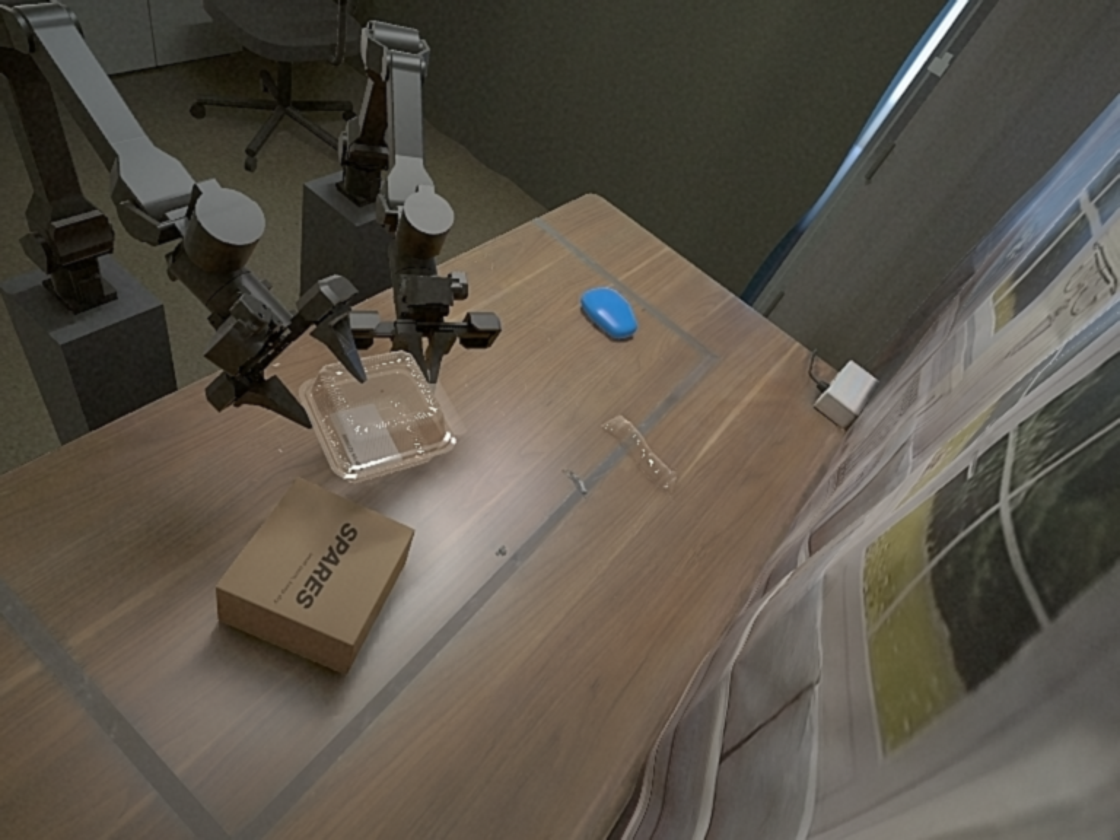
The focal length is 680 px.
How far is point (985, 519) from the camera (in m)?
0.340
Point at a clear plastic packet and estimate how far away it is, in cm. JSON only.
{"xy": [620, 428], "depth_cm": 107.7}
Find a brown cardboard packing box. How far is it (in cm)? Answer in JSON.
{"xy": [324, 569], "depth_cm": 71.4}
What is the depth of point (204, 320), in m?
2.057
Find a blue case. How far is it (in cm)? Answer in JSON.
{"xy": [621, 317], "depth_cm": 122.8}
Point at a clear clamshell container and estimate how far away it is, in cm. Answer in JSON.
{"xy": [394, 438], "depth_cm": 69.8}
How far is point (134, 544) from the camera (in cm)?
75.4
